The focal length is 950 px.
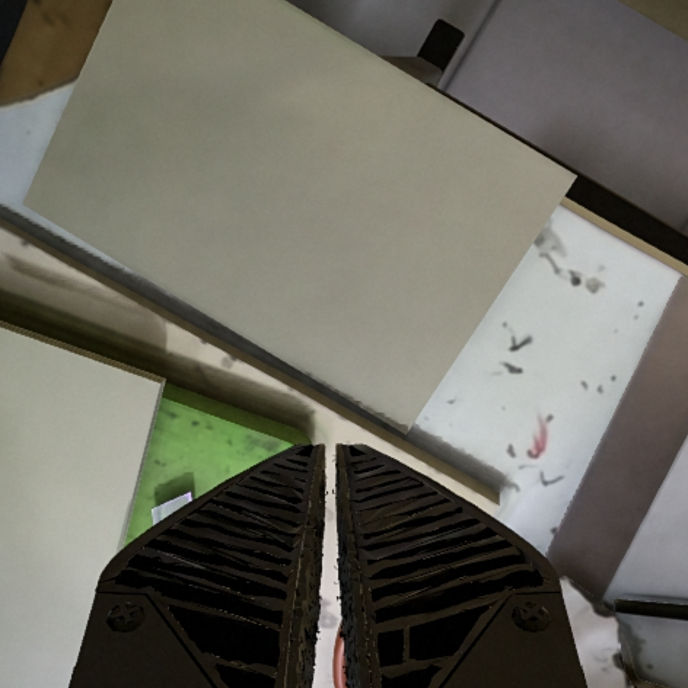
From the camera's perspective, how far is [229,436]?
0.395 m

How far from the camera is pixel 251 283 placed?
40.0cm

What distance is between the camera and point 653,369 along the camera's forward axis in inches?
15.16

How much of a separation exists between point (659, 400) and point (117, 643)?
1.039ft

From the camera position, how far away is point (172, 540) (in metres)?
0.131

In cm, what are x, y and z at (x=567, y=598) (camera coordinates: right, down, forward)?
(9.4, 10.7, 40.1)

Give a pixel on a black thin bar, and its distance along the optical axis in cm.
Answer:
(658, 607), 41.0 cm

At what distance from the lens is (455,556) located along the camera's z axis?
0.128 m

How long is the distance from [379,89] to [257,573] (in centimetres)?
27.8

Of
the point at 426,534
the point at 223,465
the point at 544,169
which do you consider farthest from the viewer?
the point at 223,465

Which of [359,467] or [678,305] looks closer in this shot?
[359,467]

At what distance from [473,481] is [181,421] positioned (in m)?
0.126

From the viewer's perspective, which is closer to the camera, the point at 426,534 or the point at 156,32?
the point at 426,534

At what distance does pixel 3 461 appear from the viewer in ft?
1.346

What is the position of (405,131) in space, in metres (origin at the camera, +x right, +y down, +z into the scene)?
(0.024, -0.083, 0.373)

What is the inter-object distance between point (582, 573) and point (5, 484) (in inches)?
9.98

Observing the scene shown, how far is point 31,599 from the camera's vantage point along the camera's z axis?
42.8 centimetres

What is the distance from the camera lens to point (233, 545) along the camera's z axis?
0.424 feet
